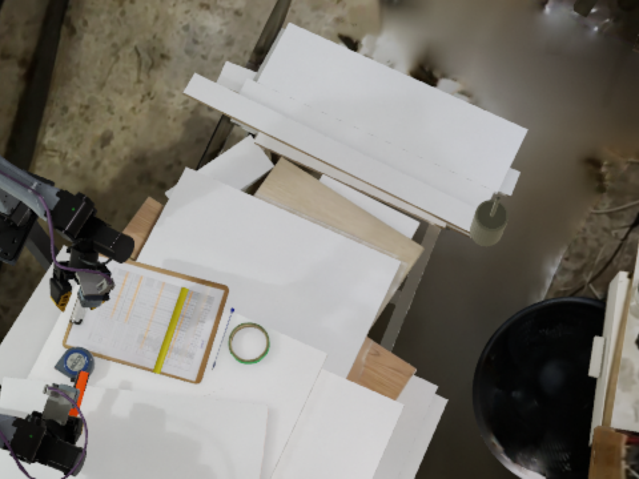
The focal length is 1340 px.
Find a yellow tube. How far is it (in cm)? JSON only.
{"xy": [160, 362], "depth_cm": 290.9}
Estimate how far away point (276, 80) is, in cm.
339.2
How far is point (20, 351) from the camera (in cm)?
299.4
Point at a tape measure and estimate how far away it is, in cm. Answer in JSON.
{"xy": [69, 361], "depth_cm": 288.6}
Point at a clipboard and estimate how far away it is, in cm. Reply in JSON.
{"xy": [135, 292], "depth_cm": 296.5}
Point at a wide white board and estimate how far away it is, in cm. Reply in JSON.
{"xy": [392, 107], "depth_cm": 336.0}
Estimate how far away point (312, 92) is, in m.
3.380
